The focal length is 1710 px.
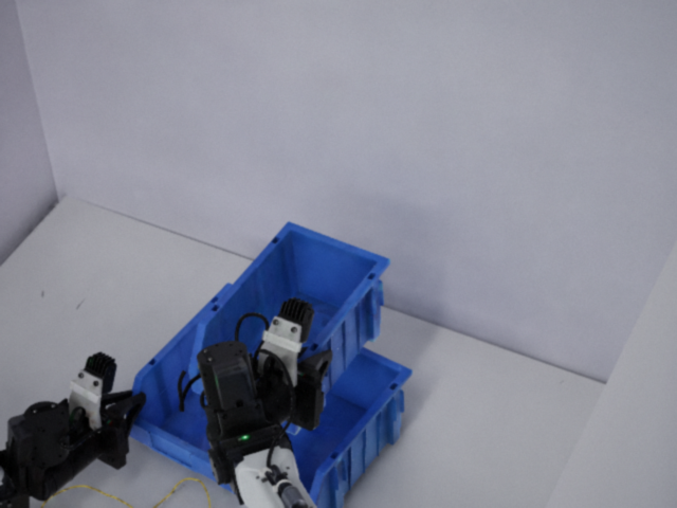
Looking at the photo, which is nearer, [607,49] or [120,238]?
[607,49]

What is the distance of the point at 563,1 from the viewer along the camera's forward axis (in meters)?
1.960

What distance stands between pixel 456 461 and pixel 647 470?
93.2cm

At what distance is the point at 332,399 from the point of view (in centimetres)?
235.5

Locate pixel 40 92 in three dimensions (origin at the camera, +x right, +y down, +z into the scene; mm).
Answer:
(-443, -240, 2545)

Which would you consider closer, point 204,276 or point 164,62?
point 164,62

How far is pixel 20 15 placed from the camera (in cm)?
245.0

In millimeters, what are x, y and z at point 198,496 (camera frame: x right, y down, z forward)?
(-184, 319, 2251)

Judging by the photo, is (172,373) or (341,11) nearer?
(341,11)

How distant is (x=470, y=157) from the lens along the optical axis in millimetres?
2197

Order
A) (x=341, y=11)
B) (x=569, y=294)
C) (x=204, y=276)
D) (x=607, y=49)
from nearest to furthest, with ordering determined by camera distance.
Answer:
1. (x=607, y=49)
2. (x=341, y=11)
3. (x=569, y=294)
4. (x=204, y=276)

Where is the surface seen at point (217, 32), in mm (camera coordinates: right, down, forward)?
(-161, -294, 2272)

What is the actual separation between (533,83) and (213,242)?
0.694m

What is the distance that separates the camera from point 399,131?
2.229m

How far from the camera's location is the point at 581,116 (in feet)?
6.767

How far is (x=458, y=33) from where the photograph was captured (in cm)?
206.8

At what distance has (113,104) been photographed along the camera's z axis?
247.8 cm

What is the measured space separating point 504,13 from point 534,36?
4.5 centimetres

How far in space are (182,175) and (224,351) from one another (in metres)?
0.670

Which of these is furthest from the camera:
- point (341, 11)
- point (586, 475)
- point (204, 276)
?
point (204, 276)

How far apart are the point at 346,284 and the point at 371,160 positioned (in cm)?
19.6

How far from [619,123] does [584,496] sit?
3.225 feet

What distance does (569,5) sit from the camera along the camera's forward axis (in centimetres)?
196.0
